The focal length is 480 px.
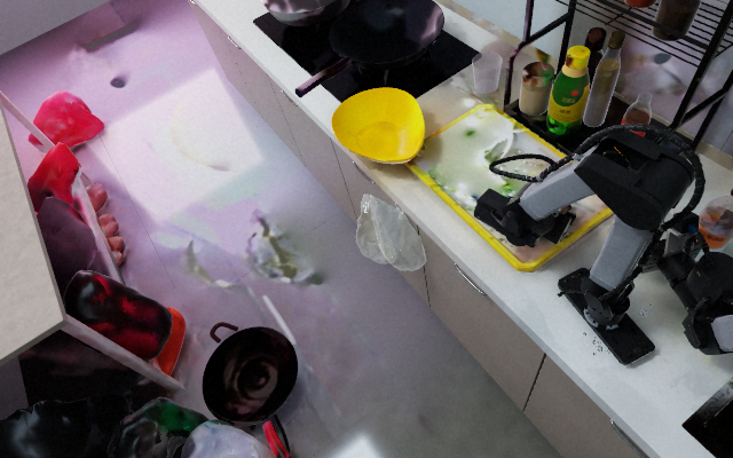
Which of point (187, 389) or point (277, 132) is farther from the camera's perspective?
point (277, 132)

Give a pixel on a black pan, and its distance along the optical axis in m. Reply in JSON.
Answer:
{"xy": [252, 392], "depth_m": 1.745}

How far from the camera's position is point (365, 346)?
181.0 centimetres

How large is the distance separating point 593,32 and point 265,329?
1.402 meters

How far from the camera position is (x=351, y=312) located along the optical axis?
1.900 metres

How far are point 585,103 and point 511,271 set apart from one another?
0.435 m

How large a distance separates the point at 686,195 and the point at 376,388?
113.9 centimetres

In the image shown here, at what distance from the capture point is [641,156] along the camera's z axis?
66.3cm

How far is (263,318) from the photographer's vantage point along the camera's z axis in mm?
1951

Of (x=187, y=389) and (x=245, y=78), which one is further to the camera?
(x=245, y=78)

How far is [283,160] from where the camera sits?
95.88 inches

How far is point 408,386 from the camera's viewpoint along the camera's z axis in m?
1.700

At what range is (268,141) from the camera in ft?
8.317

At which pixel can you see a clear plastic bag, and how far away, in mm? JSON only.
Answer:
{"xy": [389, 233], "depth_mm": 1295}

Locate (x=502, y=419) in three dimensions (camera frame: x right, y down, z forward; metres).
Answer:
(0.449, 0.631, 1.587)

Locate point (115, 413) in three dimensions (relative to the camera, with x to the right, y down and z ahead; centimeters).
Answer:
(-81.1, 59.7, 154.8)

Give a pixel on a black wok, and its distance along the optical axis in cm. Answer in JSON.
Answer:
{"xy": [373, 44], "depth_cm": 148.4}

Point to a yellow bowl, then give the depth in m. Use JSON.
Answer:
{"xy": [400, 121], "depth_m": 1.312}

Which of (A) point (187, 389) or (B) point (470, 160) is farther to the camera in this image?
(A) point (187, 389)

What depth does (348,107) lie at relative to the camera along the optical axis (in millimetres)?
1302

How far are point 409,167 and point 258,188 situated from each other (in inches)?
50.90
